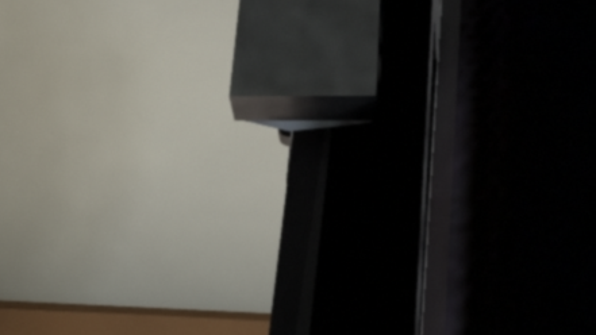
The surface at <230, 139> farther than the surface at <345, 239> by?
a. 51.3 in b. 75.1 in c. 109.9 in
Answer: b.
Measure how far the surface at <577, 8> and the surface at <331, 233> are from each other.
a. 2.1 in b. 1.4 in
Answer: b.
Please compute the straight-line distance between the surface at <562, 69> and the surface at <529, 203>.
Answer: 0.7 in
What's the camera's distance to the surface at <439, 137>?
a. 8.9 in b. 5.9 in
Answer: b.
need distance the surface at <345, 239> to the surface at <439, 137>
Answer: 0.6 in
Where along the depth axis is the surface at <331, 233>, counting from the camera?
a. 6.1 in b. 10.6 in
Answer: a.
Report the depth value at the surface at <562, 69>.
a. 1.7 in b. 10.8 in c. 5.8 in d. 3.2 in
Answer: c.
